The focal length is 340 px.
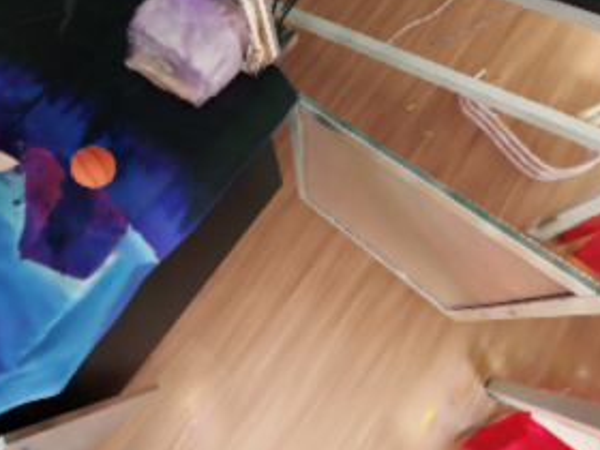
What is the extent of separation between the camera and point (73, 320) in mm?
443

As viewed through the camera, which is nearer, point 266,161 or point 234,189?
point 234,189

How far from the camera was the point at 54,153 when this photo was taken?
0.499 m

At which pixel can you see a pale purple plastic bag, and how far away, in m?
[183,52], 0.498 m

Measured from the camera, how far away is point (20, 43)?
570 millimetres

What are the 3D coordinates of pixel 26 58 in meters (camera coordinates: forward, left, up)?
(0.558, 0.546, 0.328)

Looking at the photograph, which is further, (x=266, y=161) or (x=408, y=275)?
(x=408, y=275)

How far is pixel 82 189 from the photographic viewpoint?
47.9 cm

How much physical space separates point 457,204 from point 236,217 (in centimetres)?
60.7

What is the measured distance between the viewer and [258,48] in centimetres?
49.9

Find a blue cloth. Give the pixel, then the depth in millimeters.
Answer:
(58, 256), 453 millimeters

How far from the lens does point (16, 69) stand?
0.552 metres

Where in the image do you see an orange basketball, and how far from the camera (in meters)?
(91, 159), 0.428 meters

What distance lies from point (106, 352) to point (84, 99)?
22.61 inches

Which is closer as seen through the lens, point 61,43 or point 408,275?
point 61,43

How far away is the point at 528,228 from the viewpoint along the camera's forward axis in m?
1.208

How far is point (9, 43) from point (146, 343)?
32.01 inches

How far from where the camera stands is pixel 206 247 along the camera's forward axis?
92.1 centimetres

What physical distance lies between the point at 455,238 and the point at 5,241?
0.733 m

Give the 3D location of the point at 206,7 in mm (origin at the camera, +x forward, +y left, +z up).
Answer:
(478, 152, 343)
